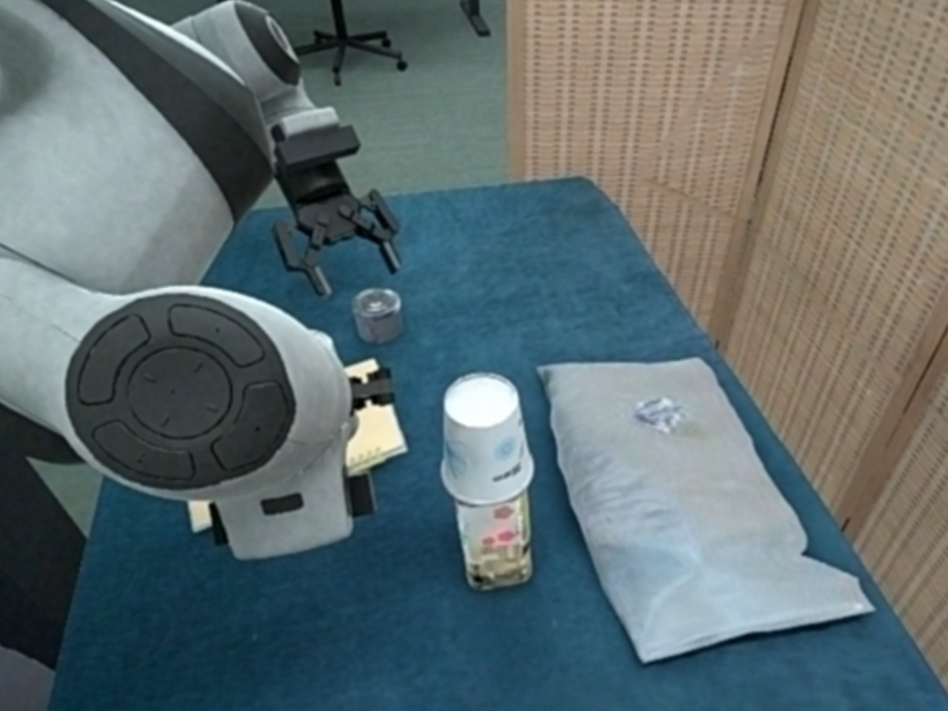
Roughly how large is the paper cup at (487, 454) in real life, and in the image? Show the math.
Real size: about 10.0 cm
Edge pixels: (487, 374), (487, 505)
Apparent size = 505 - 374 = 131 px
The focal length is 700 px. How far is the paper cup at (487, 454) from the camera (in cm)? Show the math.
Depth = focal length * real size / apparent size = 700 * 10.0 / 131 = 53.4 cm
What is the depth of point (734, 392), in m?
0.826
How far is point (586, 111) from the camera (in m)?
1.268
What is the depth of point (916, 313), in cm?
104.0
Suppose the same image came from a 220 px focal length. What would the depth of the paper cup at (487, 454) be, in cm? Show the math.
Depth = focal length * real size / apparent size = 220 * 10.0 / 131 = 16.8 cm
